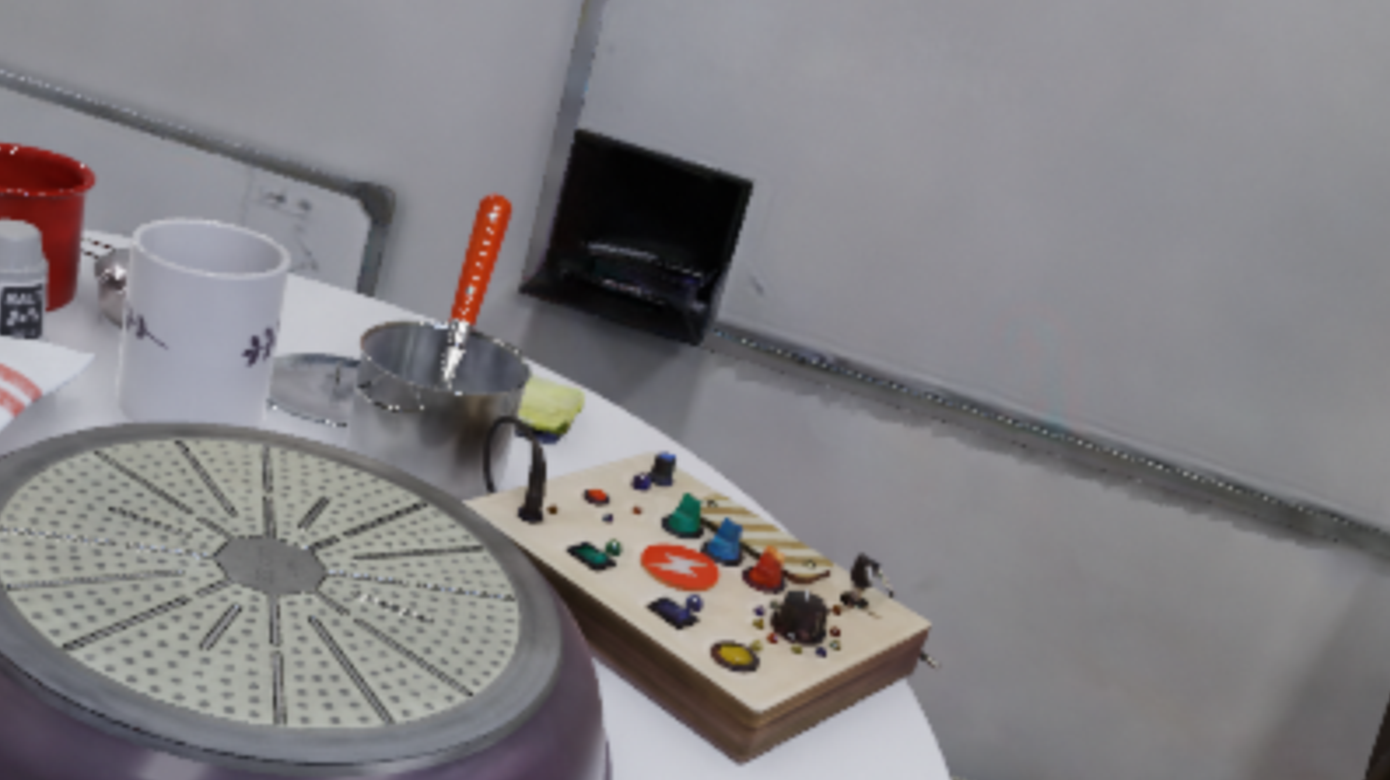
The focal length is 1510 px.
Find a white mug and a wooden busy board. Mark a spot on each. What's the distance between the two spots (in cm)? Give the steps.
White mug: at (166, 362), depth ~ 78.7 cm
Wooden busy board: at (638, 522), depth ~ 78.0 cm
Gap across the image ~ 26.0 cm
Depth gap = 78.7 - 78.0 = 0.7 cm
Total distance = sqrt(gap across the image**2 + depth gap**2) = sqrt(26.0**2 + 0.7**2) = 26.0 cm
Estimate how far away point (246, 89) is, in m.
1.714
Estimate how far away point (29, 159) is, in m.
0.928
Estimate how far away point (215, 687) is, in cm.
51.1
